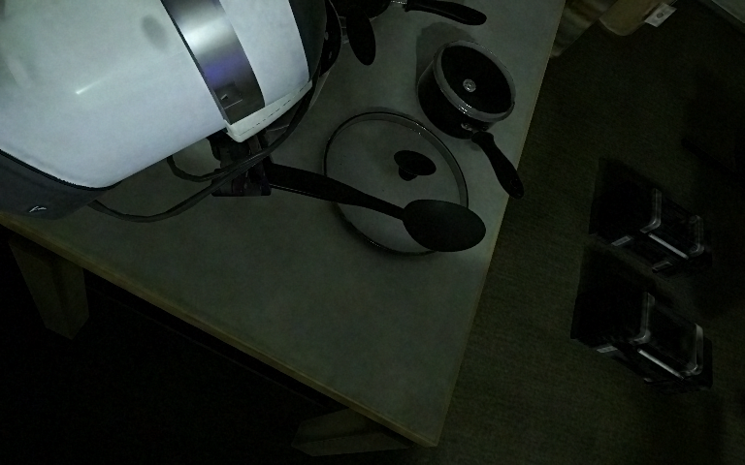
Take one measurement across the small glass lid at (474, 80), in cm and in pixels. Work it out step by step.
Actual size ≈ 15.3 cm
Opposite edges: (440, 46), (509, 115)
Apparent size = √((509 − 440)² + (115 − 46)²) = 98 px
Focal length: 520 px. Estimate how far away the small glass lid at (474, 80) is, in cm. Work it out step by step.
Depth = focal length × actual size / apparent size = 520 × 15.3 / 98 = 81.2 cm
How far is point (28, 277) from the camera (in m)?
0.66
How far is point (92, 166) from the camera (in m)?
0.22
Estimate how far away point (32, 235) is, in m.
0.55
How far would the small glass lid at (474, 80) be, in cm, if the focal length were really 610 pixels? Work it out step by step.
Depth = focal length × actual size / apparent size = 610 × 15.3 / 98 = 95.2 cm
